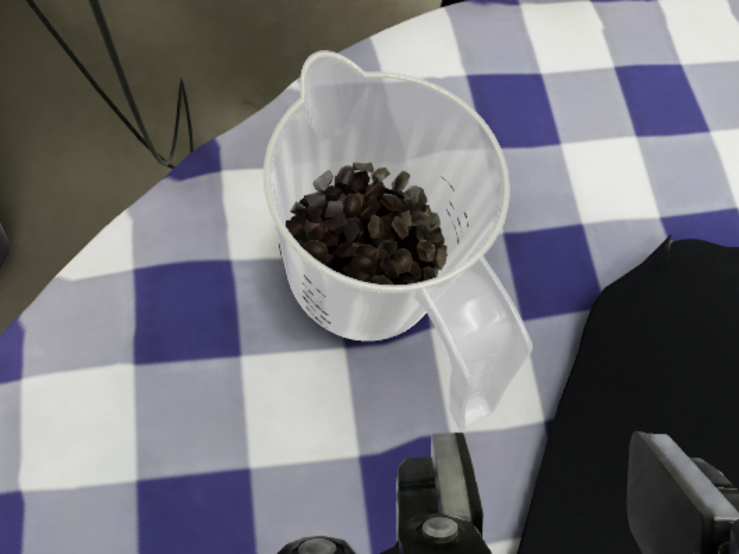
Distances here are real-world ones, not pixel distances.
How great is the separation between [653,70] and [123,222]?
0.903 ft

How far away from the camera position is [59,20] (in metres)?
1.242

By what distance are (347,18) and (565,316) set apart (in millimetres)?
1075

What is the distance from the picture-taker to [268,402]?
31.6 centimetres

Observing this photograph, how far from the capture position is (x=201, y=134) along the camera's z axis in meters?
1.195

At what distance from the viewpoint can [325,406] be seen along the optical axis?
31.8cm

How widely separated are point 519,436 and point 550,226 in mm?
99

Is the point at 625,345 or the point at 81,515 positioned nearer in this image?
the point at 81,515

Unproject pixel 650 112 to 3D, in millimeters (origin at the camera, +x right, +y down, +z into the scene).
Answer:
(143, -84, 389)

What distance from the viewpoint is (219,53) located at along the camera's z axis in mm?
1253

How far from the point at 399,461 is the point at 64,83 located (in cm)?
107.6

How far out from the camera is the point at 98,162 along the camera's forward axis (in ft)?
3.802

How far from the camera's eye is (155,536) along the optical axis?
295 mm

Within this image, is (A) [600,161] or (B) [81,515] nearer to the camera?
(B) [81,515]

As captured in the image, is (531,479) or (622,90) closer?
(531,479)

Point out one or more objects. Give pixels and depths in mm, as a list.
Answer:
- clear plastic measuring cup (345, 126): 297 mm

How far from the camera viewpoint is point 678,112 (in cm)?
39.0

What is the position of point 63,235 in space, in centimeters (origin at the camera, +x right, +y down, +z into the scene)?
(-43.1, -6.0, 111.2)
